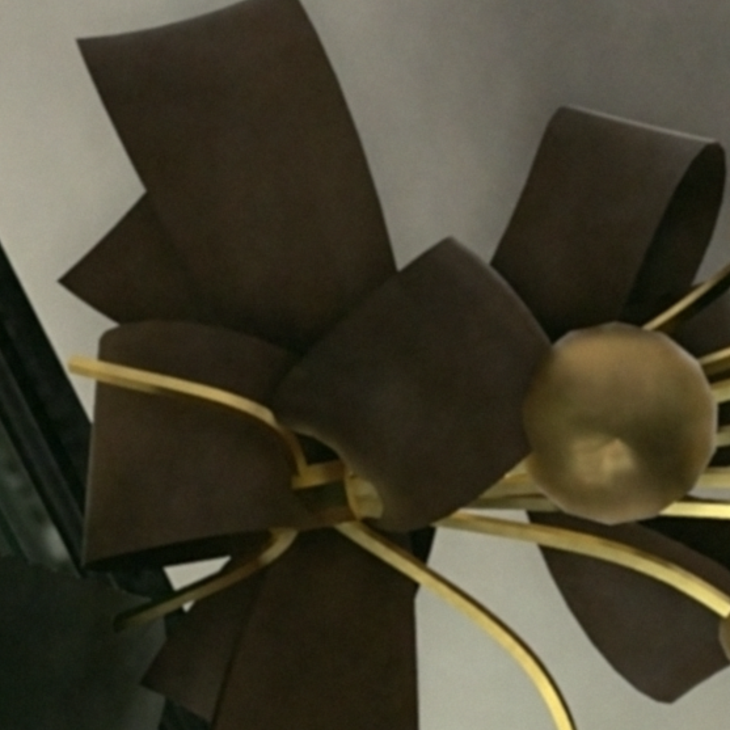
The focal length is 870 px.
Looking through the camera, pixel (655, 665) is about 90 millimetres away.
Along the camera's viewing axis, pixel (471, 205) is 132 millimetres out.
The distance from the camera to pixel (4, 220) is 140 millimetres.
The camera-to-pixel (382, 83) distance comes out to 130 millimetres.
